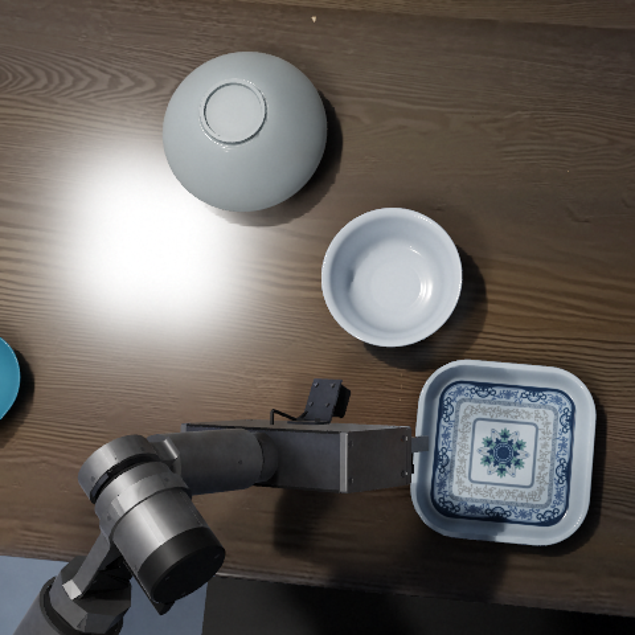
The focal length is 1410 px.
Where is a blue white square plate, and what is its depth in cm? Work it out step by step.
Pixel: (484, 438)
Endpoints: (495, 542), (511, 364)
Size in the image = sqrt((511 - 495)**2 + (542 - 364)**2) = 179 px
Real size ~ 15.0 cm
Distance = focal length * real size / size in the image = 1410 * 15.0 / 179 = 118.2 cm
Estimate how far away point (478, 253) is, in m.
1.238
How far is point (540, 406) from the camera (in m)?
1.209
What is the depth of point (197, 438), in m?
0.952
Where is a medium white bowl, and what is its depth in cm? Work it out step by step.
Pixel: (390, 289)
Endpoints: (321, 277), (462, 277)
Size in the image = 462 - 321 = 141 px
Real size ~ 11.9 cm
Distance = focal length * real size / size in the image = 1410 * 11.9 / 141 = 119.0 cm
